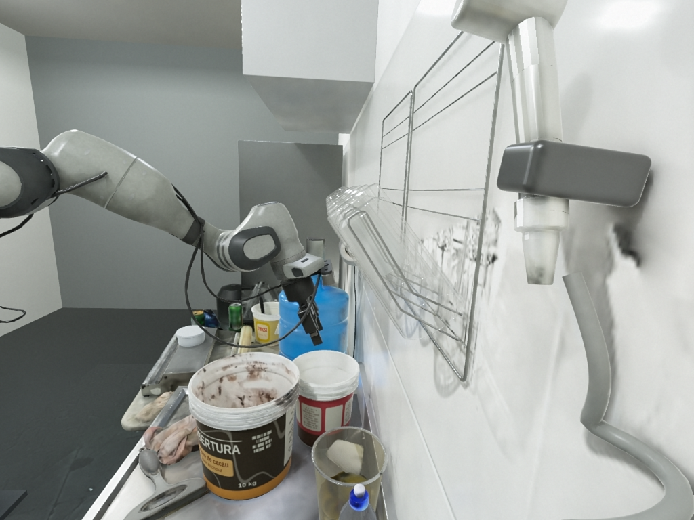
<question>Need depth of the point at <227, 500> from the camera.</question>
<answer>approximately 723 millimeters</answer>
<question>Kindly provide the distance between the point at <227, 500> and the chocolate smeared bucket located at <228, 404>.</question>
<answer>approximately 208 millimeters</answer>
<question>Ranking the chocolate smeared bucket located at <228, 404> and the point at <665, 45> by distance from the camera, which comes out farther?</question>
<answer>the chocolate smeared bucket located at <228, 404></answer>
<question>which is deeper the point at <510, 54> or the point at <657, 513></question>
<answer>the point at <510, 54></answer>
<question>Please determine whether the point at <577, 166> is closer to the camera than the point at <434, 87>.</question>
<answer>yes</answer>
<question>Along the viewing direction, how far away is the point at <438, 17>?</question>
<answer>approximately 437 millimeters</answer>
